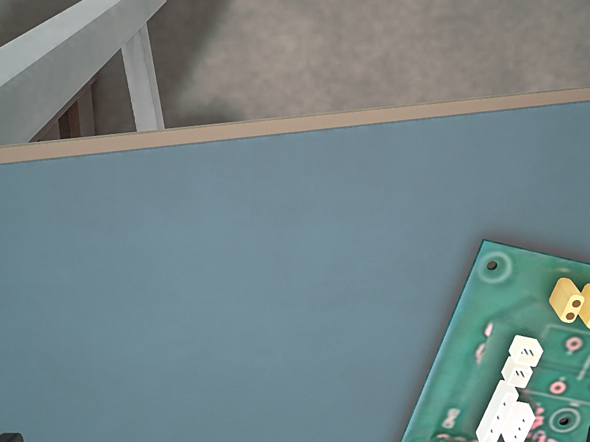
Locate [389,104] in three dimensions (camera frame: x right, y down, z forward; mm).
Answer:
(129, -158, 968)

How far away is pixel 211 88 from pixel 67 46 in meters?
0.477

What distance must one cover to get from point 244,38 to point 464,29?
28.7 cm

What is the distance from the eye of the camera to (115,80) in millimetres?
946

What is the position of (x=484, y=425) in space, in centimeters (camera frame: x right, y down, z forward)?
(6.6, 7.1, 24.8)

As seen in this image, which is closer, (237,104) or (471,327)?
(471,327)

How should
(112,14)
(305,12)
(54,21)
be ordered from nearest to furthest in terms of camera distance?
1. (54,21)
2. (112,14)
3. (305,12)

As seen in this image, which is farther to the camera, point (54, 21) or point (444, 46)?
point (444, 46)

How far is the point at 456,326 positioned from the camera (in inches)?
9.25

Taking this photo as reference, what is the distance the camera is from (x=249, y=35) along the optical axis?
925 millimetres

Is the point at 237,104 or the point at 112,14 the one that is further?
the point at 237,104

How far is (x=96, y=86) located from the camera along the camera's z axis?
94.9 cm

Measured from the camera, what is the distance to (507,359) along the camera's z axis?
0.241 metres

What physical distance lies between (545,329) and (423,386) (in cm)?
4.5

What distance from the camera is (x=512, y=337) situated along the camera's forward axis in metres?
0.237

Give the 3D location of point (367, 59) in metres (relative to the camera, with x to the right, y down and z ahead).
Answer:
(0.095, -0.213, 0.941)

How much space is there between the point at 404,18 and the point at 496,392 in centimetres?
75.0

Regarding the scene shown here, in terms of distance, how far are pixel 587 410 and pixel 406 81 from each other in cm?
75.0

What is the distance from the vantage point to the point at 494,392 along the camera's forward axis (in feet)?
0.809

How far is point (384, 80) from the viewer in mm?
953

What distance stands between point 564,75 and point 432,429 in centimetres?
81.6

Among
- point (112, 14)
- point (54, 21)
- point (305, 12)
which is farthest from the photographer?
point (305, 12)

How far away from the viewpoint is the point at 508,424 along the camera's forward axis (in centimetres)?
25.1
